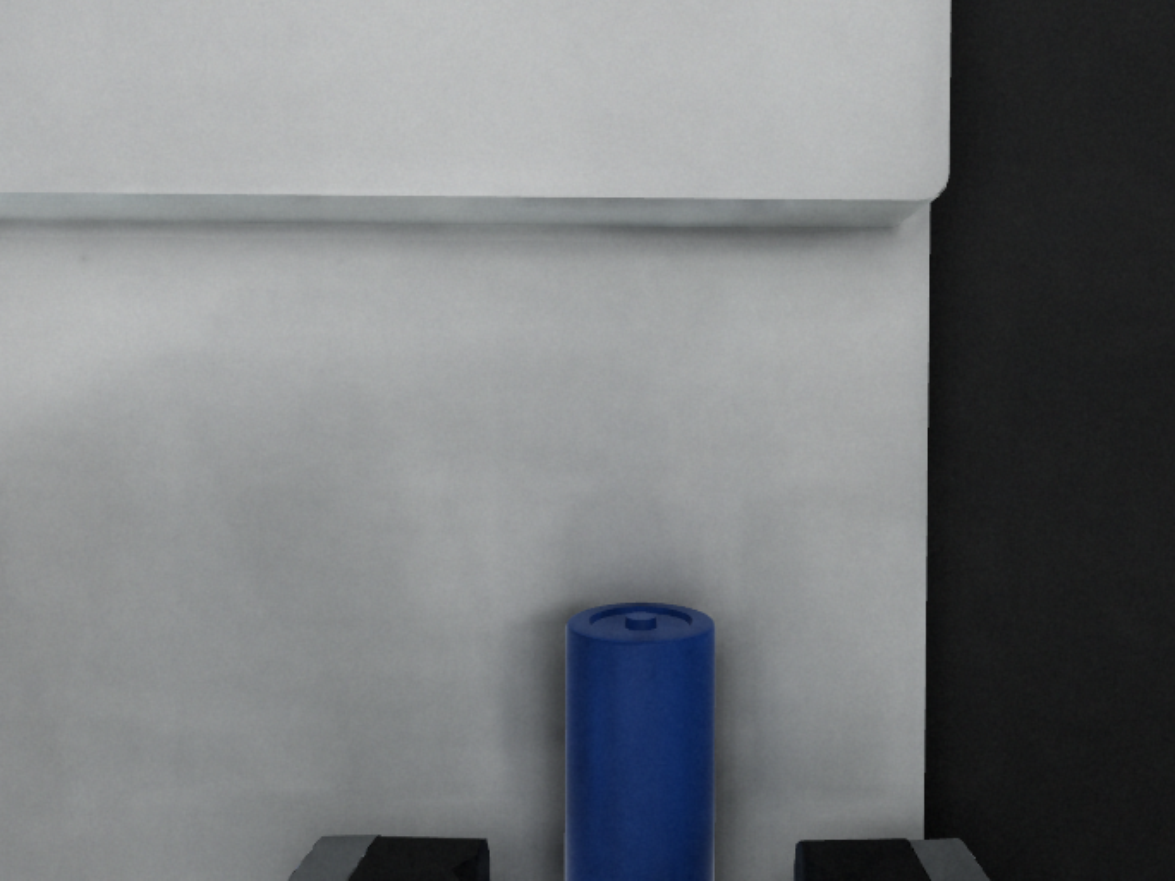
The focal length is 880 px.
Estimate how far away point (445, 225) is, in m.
0.09
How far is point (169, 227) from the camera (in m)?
0.09
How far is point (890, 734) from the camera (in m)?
0.09
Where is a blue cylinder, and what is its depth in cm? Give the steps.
Position in the image: (614, 749)
Edges: (565, 741), (714, 741)
Size in pixels = 714 - 565 = 149 px
Actual size: about 1.4 cm
Depth = focal length * actual size / size in pixels = 880 * 1.4 / 149 = 8.3 cm
